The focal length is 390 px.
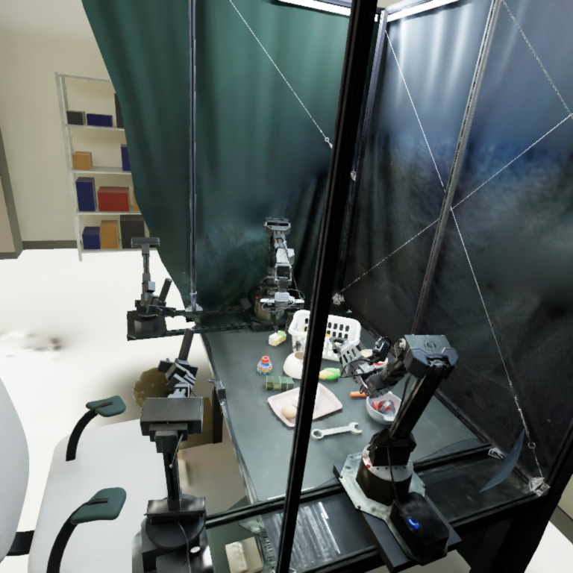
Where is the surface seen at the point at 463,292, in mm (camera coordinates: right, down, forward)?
(578, 21, 1277)

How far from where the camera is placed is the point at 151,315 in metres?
1.54

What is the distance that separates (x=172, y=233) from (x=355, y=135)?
1.35 meters

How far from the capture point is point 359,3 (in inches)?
15.41

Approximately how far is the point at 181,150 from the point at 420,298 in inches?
42.35

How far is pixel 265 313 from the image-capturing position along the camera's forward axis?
172.2 cm

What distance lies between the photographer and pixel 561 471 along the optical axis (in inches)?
39.54

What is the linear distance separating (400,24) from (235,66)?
659 mm

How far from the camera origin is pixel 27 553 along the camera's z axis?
1159 millimetres

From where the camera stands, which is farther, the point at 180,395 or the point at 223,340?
the point at 223,340

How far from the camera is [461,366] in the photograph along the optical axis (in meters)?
1.31

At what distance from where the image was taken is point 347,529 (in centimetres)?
91.6

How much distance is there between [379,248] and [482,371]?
67.5 centimetres

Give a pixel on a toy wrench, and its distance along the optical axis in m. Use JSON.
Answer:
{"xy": [329, 433], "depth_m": 1.176}

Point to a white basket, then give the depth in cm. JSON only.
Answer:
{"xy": [355, 333], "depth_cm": 154.7}

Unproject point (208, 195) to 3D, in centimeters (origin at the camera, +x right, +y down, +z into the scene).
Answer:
(-32.2, -37.8, 161.9)

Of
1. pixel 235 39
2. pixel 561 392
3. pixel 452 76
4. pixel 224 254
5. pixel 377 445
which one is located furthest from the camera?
pixel 224 254

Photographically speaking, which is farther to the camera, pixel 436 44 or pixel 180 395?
pixel 436 44

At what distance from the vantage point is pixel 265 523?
0.91 meters
